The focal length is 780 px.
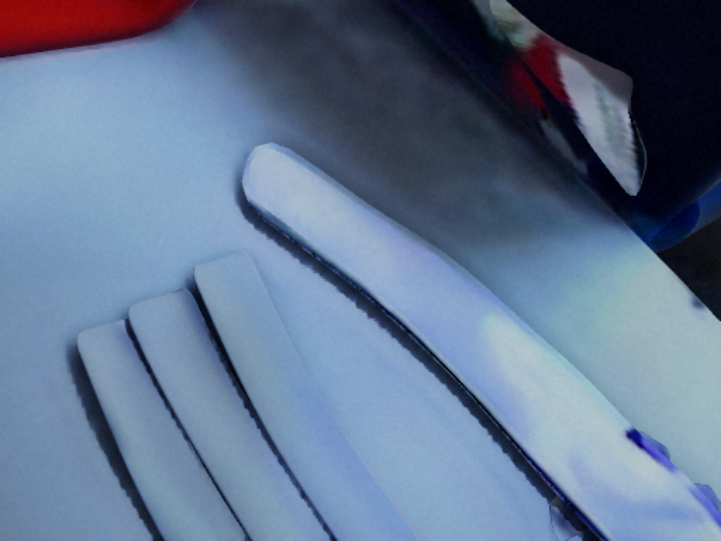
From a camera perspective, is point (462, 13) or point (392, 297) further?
point (462, 13)

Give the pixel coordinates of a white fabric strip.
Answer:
(179,496)

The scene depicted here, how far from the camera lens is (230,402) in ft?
1.46

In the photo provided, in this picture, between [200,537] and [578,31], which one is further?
[578,31]

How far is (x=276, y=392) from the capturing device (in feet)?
1.46

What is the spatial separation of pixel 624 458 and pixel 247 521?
0.715 feet

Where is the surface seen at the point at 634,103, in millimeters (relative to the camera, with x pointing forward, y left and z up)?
(485, -171, 104)

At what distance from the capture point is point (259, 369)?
1.472ft

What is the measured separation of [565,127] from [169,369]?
0.32 m

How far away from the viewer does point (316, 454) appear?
0.43 meters

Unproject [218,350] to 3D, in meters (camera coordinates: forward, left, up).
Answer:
(0.455, 0.083, -0.047)

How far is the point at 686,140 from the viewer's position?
1.535ft

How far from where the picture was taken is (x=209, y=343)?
456mm

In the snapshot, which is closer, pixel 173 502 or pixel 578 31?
pixel 173 502

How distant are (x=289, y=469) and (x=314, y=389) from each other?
4.9cm

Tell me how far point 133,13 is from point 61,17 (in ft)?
0.16

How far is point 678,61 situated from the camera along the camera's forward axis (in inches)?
17.42

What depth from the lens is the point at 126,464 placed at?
1.359 ft
